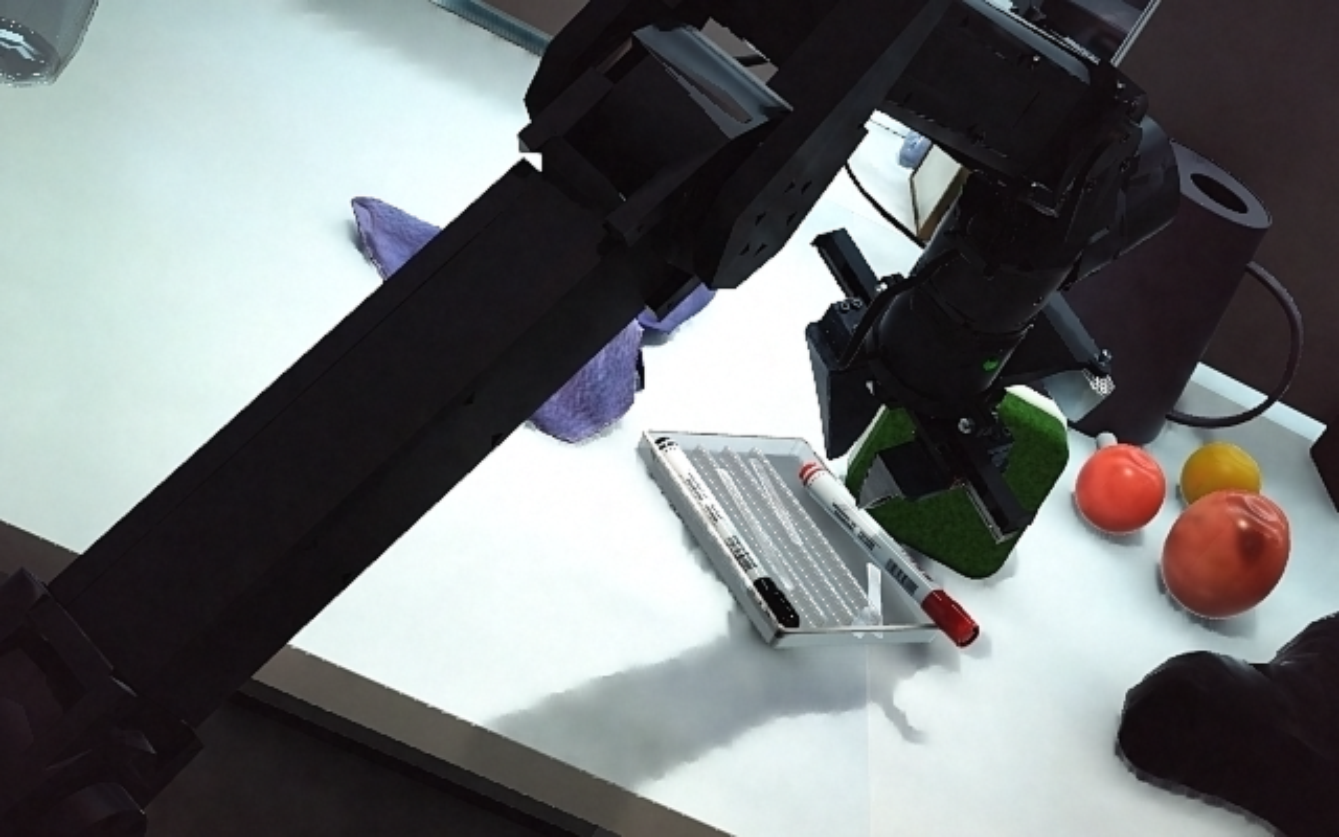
From where the picture was taken, the black-capped marker at (739, 551) is about 102.9 cm away.
The real width of the toy tomato at (1204, 551) is roughly 8.0 cm.
